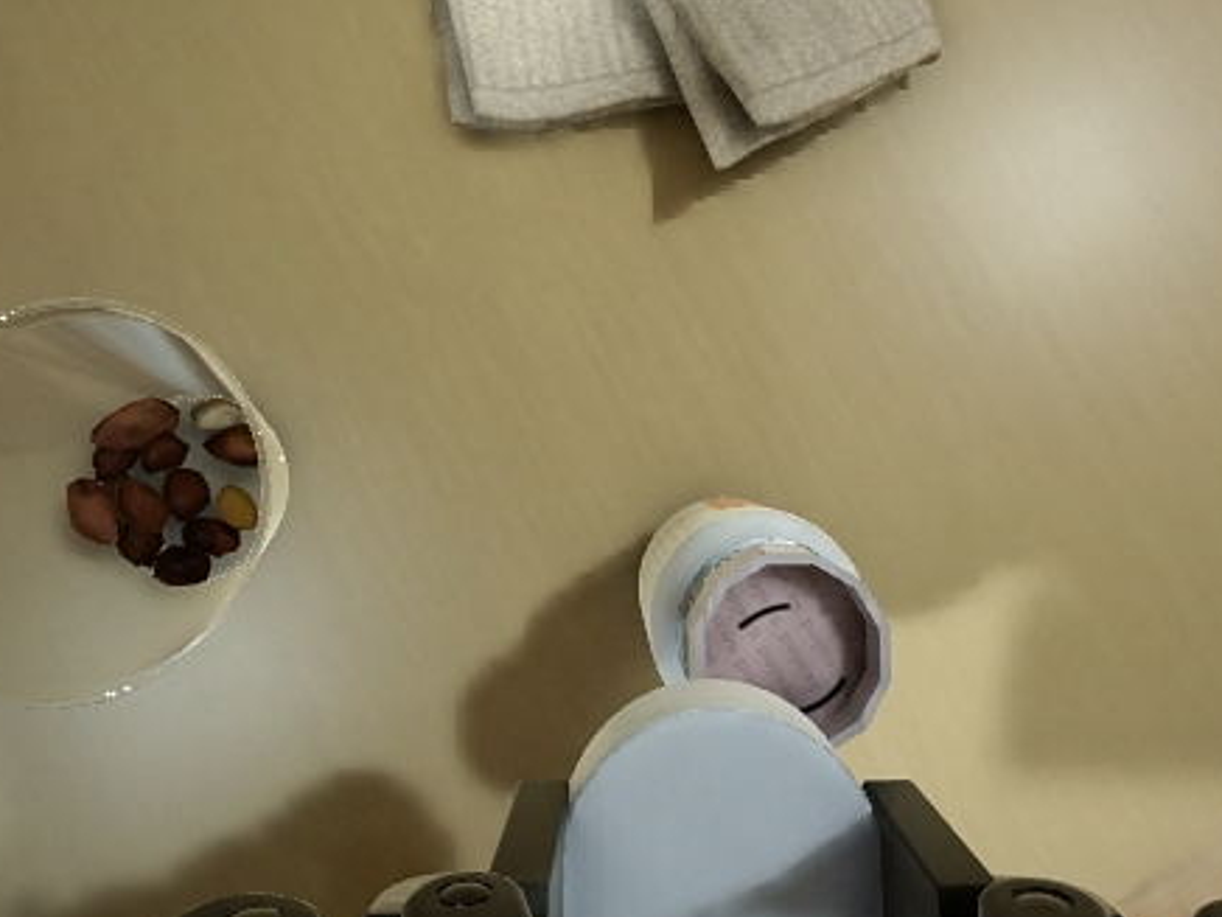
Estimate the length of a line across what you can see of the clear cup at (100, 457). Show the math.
Real size ~ 8.9 cm
Opposite edges: (100, 300), (100, 703)
Size in the image = 703 - 300 = 403 px
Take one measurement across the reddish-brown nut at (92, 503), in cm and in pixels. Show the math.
Real size ~ 1.6 cm
Opposite edges: (92, 480), (92, 541)
Size in the image = 541 - 480 = 61 px
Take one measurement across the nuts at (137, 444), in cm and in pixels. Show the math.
Real size ~ 2.0 cm
Opposite edges: (125, 404), (146, 473)
Size in the image = sqrt((146 - 125)**2 + (473 - 404)**2) = 72 px
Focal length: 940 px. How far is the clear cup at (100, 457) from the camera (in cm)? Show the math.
Distance from the camera = focal length * real size / size in the image = 940 * 8.9 / 403 = 20.8 cm
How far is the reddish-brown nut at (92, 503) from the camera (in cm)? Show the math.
Distance from the camera = focal length * real size / size in the image = 940 * 1.6 / 61 = 24.7 cm
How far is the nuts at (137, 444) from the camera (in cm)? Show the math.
Distance from the camera = focal length * real size / size in the image = 940 * 2.0 / 72 = 26.1 cm
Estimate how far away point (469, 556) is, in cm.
27.1
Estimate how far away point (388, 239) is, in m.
0.282
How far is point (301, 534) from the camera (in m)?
0.270
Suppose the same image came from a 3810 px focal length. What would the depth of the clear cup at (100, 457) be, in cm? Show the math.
Distance from the camera = focal length * real size / size in the image = 3810 * 8.9 / 403 = 84.1 cm
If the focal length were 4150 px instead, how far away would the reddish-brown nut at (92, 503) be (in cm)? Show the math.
Distance from the camera = focal length * real size / size in the image = 4150 * 1.6 / 61 = 108.9 cm
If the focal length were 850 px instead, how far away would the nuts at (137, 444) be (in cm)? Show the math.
Distance from the camera = focal length * real size / size in the image = 850 * 2.0 / 72 = 23.6 cm
